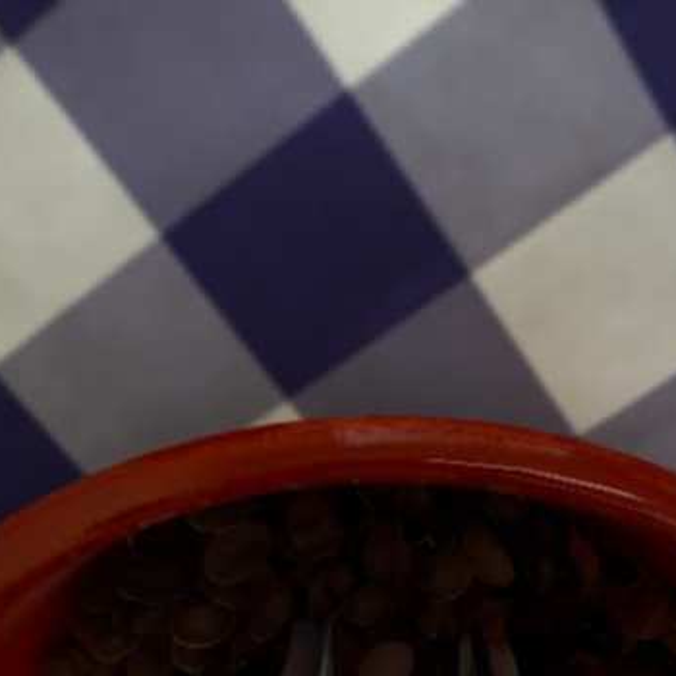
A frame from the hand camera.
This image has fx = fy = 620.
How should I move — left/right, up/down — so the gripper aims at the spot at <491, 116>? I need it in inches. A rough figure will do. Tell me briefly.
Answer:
Move 1 in right and 4 in up.
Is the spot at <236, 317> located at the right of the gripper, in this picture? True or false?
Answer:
false
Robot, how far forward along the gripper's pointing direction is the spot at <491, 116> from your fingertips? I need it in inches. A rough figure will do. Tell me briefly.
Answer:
That'd be 1 in.
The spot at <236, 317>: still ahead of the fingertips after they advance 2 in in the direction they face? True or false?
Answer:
false
